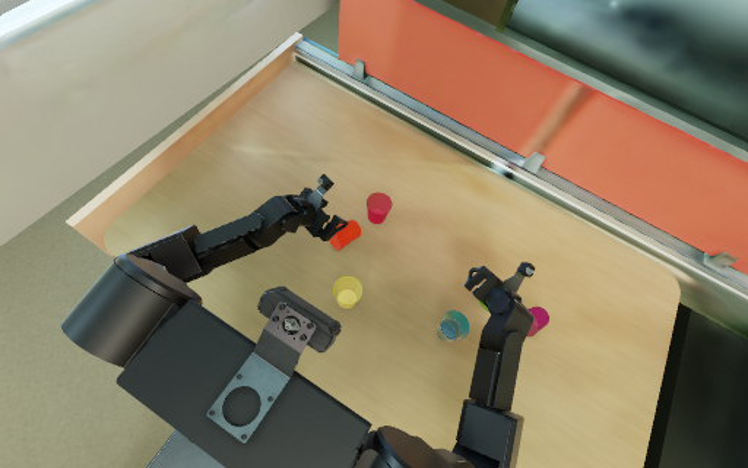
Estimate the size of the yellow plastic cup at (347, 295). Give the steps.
True size ≈ 8.8 cm
Edge pixels: (347, 276), (347, 308)
Size in pixels = 308 - 276 = 32 px
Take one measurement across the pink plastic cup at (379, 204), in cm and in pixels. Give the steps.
True size ≈ 9.3 cm
Edge pixels: (379, 193), (379, 223)
Size in pixels = 223 - 193 = 30 px
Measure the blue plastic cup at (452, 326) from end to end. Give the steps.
True size ≈ 8.1 cm
Edge pixels: (452, 310), (452, 340)
Size in pixels = 340 - 310 = 30 px
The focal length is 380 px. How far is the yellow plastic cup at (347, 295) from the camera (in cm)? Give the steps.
Distance = focal length · true size / size in pixels = 380 · 8.8 / 32 = 104.5 cm
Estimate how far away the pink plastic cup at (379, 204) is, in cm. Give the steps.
Distance = focal length · true size / size in pixels = 380 · 9.3 / 30 = 117.8 cm
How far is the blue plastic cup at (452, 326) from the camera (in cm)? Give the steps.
Distance = focal length · true size / size in pixels = 380 · 8.1 / 30 = 102.6 cm
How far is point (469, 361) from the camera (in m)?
1.02
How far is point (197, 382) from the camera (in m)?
0.41
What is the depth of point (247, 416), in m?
0.40
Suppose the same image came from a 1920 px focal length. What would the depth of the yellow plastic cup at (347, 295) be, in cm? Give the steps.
Distance = focal length · true size / size in pixels = 1920 · 8.8 / 32 = 528.0 cm
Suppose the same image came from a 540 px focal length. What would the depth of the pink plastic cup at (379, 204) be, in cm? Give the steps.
Distance = focal length · true size / size in pixels = 540 · 9.3 / 30 = 167.4 cm
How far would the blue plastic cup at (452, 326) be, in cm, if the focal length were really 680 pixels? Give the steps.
Distance = focal length · true size / size in pixels = 680 · 8.1 / 30 = 183.6 cm
